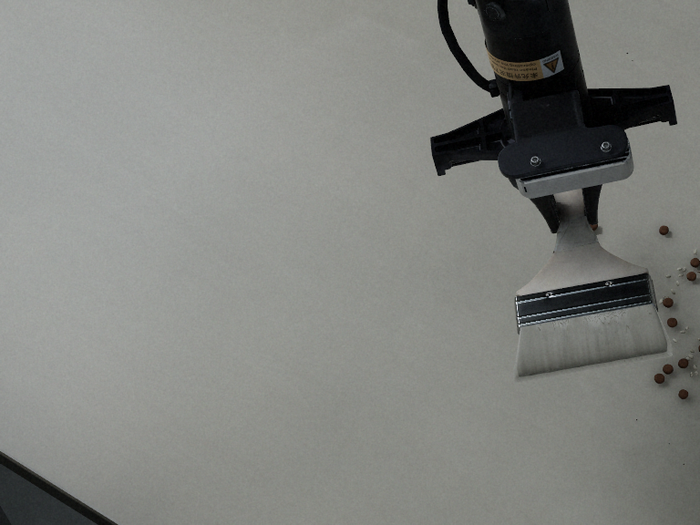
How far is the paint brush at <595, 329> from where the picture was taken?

The distance from the camera to the paint brush at <595, 329> is 1.25m.

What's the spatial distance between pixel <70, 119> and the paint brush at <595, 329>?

Measured in 3D, the distance from pixel <70, 119> to the paint brush at <595, 329> is 0.51m.

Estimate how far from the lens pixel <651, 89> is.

The z-distance from the camera to pixel <651, 89> is 1.28m.

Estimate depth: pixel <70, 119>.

From the lens, pixel <70, 119> is about 1.54m away.

